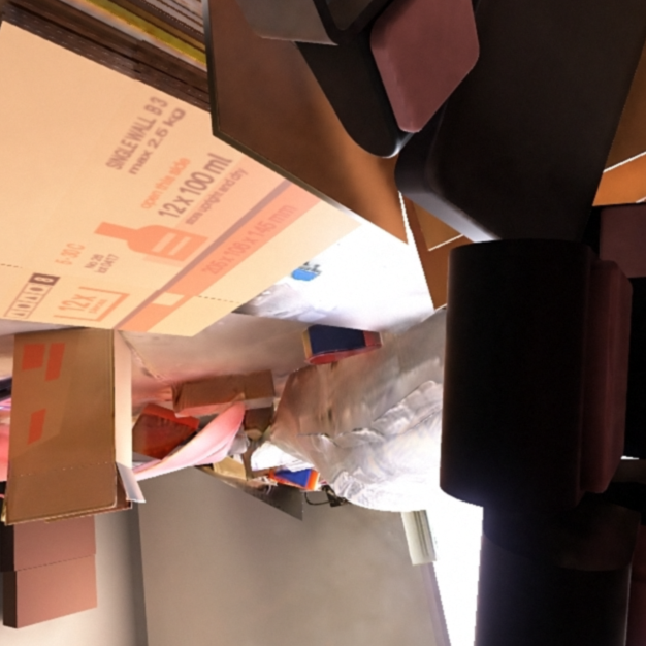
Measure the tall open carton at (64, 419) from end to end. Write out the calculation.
Physical span: about 30.1 cm
Edge pixels: (56, 330), (73, 517)
Span in pixels = sqrt((73 - 56)^2 + (517 - 330)^2) = 188 px
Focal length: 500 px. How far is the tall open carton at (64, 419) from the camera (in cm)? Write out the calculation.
Distance = focal length * physical span / span in pixels = 500 * 30.1 / 188 = 80.1 cm
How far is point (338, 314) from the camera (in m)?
0.880
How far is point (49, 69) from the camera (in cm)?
22.2
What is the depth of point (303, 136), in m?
0.164
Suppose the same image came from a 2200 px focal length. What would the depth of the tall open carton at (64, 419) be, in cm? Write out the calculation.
Distance = focal length * physical span / span in pixels = 2200 * 30.1 / 188 = 352.2 cm
